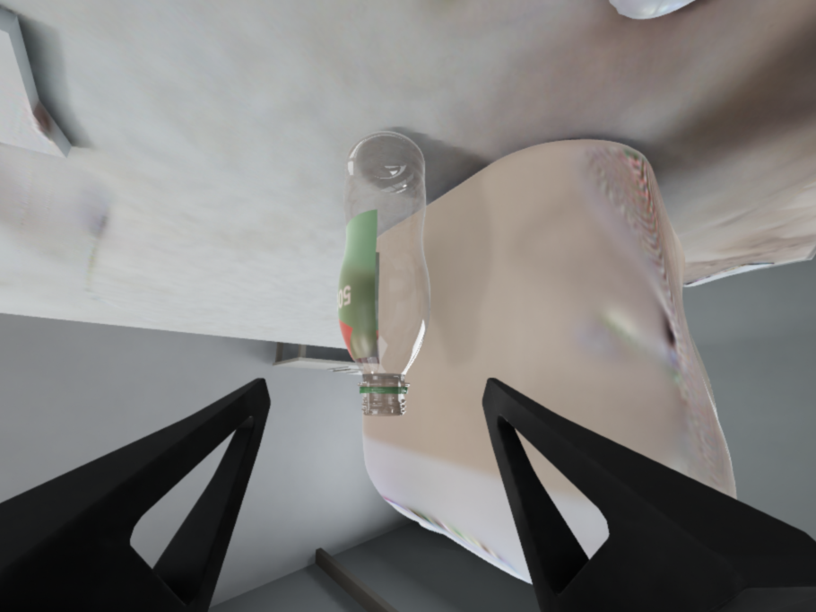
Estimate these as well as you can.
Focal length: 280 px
How far away along the pointing direction is the white angular block from the gripper fingertips, in cm?
=> roughly 11.6 centimeters
If we only count the gripper's forward direction, how far is the clear plastic bottle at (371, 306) from the fingertips, in cm?
=> roughly 5.5 centimeters
After going 5 centimeters forward, am I still short of the point at (439, 301)?
=> yes
